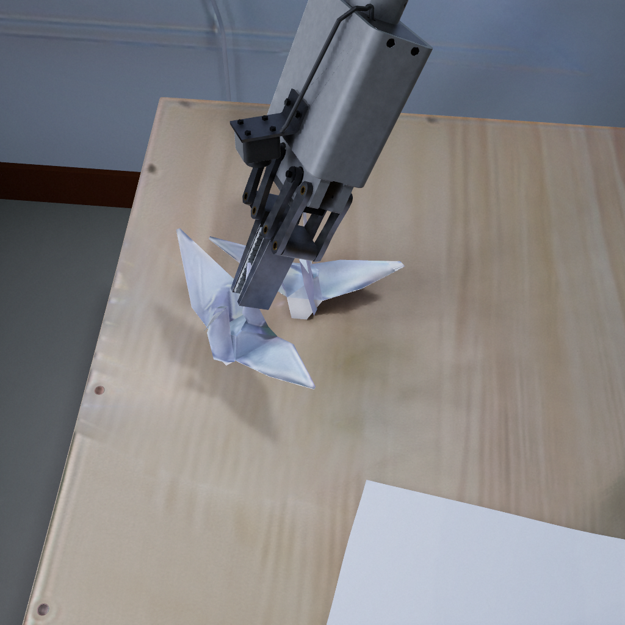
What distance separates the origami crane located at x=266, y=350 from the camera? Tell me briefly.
Approximately 25.6in.
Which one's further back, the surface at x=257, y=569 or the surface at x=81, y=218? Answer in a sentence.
The surface at x=81, y=218 is further.
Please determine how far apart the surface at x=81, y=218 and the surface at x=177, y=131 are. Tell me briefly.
About 35.3in apart.
